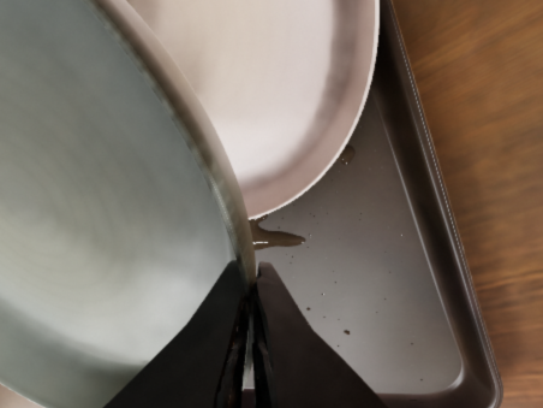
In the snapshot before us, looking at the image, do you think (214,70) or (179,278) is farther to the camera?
(214,70)

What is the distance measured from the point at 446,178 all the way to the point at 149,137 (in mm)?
126

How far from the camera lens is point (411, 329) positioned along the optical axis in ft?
0.691

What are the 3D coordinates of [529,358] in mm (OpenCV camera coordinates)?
(130, 77, 197)

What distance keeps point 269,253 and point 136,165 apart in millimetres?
128

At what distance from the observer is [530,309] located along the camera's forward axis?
183 millimetres

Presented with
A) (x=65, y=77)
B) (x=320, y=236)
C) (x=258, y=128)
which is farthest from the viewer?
(x=320, y=236)

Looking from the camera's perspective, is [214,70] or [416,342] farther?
[416,342]

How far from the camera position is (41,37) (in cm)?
9.1

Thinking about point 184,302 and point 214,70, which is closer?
point 184,302

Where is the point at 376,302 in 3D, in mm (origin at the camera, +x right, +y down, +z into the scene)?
(56, 53, 210)

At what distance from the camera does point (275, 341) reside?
61 millimetres

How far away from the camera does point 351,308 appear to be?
0.218 meters

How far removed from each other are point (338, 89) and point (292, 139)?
0.104 feet

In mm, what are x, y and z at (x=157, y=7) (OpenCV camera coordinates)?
(-46, -79, 156)

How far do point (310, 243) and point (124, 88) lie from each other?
13.6 centimetres

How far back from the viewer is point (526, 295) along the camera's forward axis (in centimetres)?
18.0

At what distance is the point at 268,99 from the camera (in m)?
0.167

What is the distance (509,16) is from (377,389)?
21.2cm

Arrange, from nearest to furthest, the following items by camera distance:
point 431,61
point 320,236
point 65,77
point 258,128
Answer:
point 65,77 < point 431,61 < point 258,128 < point 320,236

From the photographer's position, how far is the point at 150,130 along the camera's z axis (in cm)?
9.4

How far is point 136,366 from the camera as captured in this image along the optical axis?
159mm

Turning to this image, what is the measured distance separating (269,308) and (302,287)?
156 mm
